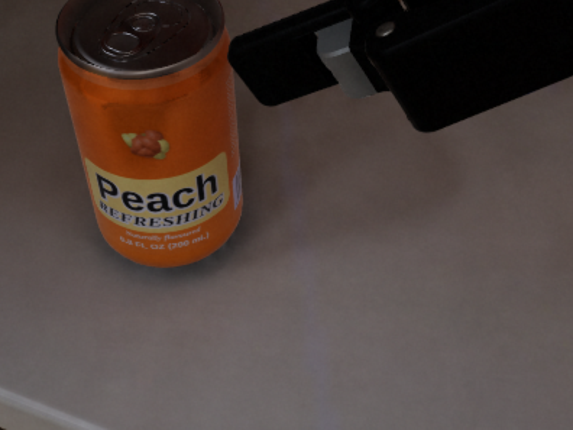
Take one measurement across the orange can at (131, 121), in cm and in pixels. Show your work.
True size ≈ 5.3 cm
Edges: (74, 128), (235, 111)
Apparent size = √((235 - 74)² + (128 - 111)²) = 162 px
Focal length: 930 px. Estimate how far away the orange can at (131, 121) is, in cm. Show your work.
Distance = focal length × true size / apparent size = 930 × 5.3 / 162 = 30.4 cm
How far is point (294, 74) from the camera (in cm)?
24.6
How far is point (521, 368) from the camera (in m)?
0.334
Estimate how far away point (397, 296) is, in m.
0.353
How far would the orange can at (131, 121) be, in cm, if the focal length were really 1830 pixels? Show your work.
Distance = focal length × true size / apparent size = 1830 × 5.3 / 162 = 59.9 cm
